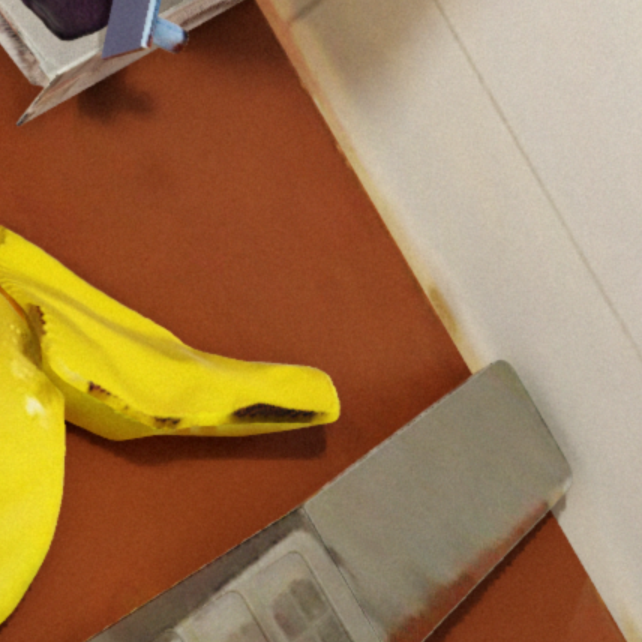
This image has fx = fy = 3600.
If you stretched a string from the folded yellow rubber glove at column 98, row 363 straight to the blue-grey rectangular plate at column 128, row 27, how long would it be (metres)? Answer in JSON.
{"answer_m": 0.17}
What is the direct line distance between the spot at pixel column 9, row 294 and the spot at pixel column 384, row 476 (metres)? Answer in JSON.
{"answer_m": 0.22}
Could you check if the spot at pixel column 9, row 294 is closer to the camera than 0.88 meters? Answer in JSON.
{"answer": false}
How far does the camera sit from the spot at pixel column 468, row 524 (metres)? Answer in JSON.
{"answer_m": 1.91}
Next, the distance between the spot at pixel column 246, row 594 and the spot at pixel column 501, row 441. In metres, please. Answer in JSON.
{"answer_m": 0.22}
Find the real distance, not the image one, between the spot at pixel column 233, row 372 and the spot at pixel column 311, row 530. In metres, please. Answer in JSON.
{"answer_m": 0.10}
